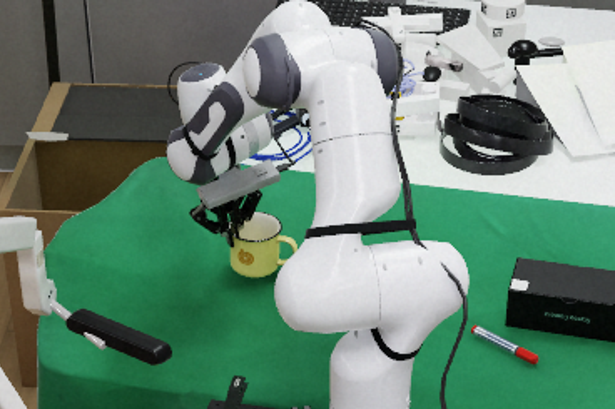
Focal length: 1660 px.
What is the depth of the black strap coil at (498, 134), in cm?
327.6
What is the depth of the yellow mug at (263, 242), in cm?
295.7
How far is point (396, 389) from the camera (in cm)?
223.8
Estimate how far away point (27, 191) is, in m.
3.841
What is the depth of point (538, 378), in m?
2.680
